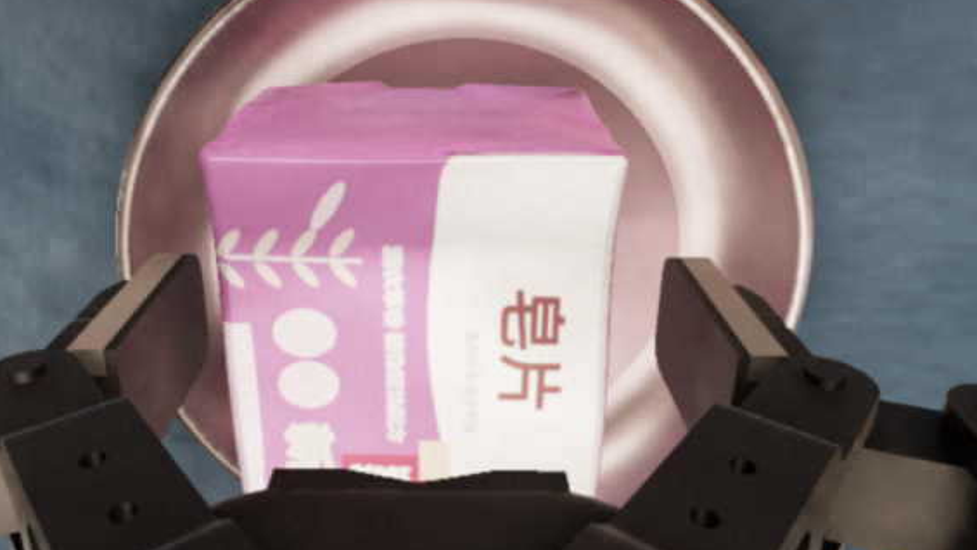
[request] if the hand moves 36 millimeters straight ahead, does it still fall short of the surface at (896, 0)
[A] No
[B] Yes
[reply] [A]
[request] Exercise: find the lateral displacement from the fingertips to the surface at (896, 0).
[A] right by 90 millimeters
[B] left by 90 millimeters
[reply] [A]
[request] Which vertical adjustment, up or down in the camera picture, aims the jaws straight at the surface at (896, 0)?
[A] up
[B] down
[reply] [A]
